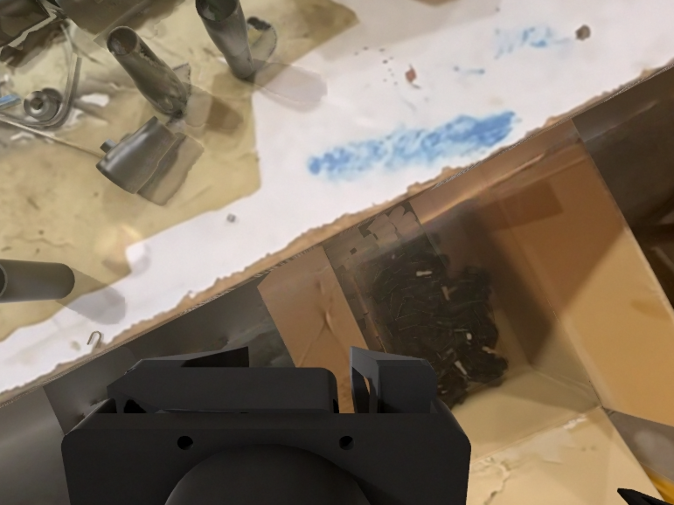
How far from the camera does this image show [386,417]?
0.079 meters

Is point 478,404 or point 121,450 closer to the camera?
point 121,450

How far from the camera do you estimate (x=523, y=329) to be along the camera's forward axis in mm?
572

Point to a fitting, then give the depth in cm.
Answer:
(17, 280), 15.4 cm

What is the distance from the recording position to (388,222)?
2.134ft

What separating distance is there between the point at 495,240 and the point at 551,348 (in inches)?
7.73

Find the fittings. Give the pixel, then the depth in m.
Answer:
(420, 273), 0.627 m

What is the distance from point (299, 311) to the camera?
446 mm

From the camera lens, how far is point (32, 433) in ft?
1.728

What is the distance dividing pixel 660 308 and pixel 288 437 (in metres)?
0.485

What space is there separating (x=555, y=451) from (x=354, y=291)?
39.3cm

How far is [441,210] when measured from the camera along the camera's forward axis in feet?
2.211

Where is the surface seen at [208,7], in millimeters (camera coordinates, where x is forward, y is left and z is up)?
(170, 71, 132)

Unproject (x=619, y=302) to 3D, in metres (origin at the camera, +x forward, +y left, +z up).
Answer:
(0.402, -0.352, -0.066)

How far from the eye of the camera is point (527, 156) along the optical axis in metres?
0.431

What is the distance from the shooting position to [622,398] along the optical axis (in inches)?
17.23
